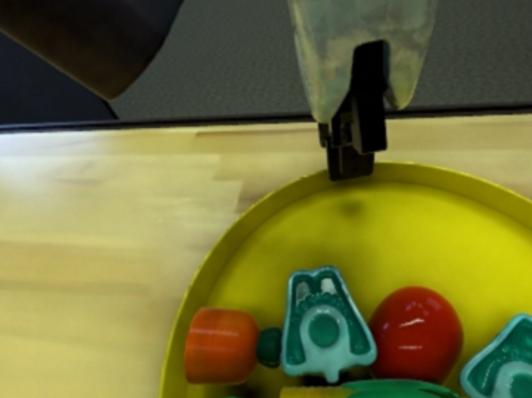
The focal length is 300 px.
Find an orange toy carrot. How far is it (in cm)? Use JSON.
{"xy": [224, 341], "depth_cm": 15.0}
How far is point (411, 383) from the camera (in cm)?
13.2
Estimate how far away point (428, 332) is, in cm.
14.8
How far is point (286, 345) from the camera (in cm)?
15.8
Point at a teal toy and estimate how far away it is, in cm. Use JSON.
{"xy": [510, 379], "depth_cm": 13.4}
